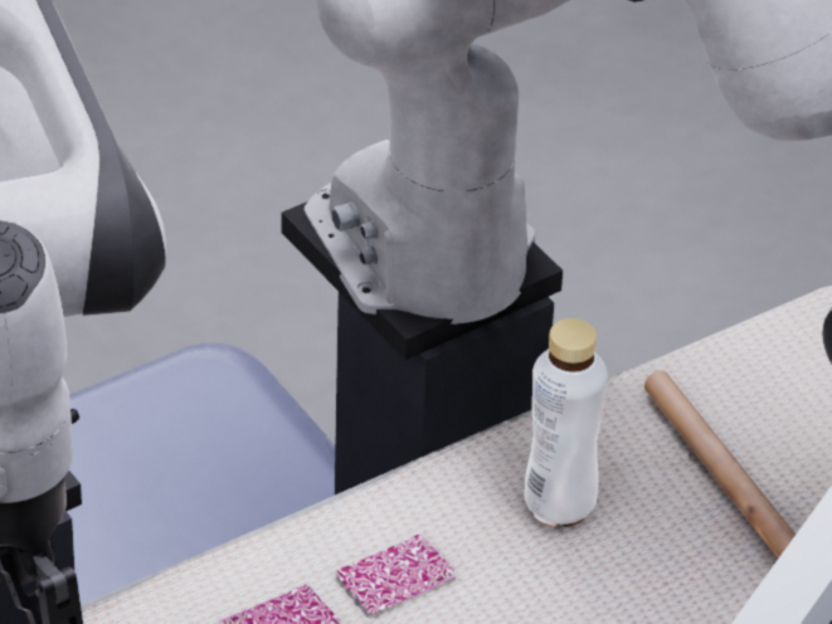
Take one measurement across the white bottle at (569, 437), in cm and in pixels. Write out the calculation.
Actual span: about 5.1 cm
Edges: (533, 435), (596, 440)
Span in the image = sqrt((596 - 533)^2 + (440 - 435)^2) = 63 px
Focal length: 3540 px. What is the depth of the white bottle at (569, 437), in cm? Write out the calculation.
Depth = focal length * actual span / span in the image = 3540 * 5.1 / 63 = 286.6 cm
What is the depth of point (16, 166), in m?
2.718
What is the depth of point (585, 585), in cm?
291.9
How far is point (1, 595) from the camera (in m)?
2.976
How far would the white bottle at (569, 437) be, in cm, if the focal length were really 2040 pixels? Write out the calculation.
Depth = focal length * actual span / span in the image = 2040 * 5.1 / 63 = 165.1 cm
